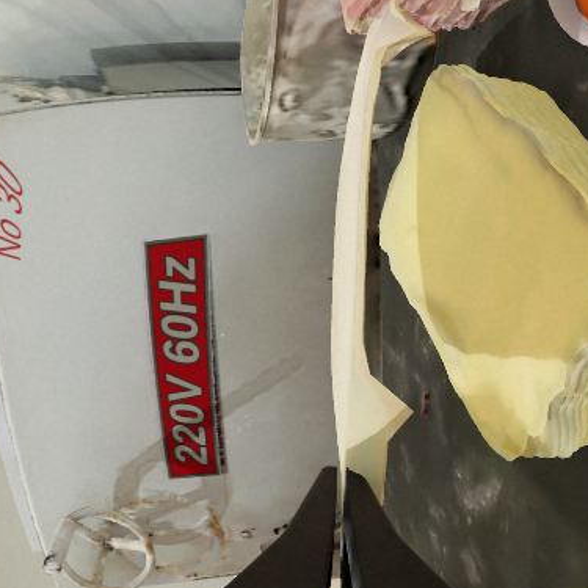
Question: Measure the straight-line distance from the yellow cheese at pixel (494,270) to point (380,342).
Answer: 15.3 inches

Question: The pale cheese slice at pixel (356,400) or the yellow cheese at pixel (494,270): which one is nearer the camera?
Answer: the pale cheese slice

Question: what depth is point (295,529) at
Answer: 2.9 inches

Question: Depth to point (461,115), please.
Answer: 7.4 inches

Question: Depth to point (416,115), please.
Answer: 9.0 inches

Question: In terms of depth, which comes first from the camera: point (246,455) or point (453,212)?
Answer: point (453,212)

